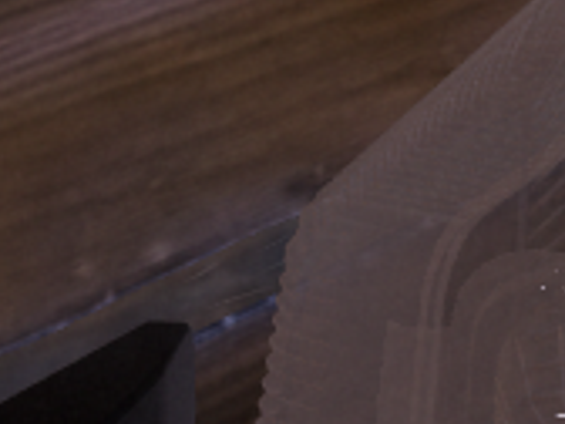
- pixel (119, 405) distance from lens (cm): 9
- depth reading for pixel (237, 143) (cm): 32
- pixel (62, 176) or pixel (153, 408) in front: pixel (153, 408)
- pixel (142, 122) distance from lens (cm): 33
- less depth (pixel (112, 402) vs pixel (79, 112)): pixel (112, 402)
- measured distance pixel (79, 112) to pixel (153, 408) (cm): 24
